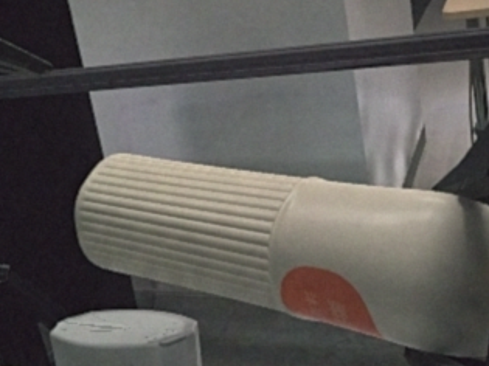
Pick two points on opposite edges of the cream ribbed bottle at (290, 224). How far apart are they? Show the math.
True span ~ 4.9 cm
Opposite edges: (276, 309), (298, 177)
Apparent span = sqrt((298 - 276)**2 + (309 - 177)**2) = 134 px
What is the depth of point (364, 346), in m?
1.64
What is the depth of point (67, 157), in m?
1.74
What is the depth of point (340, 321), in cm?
24.5
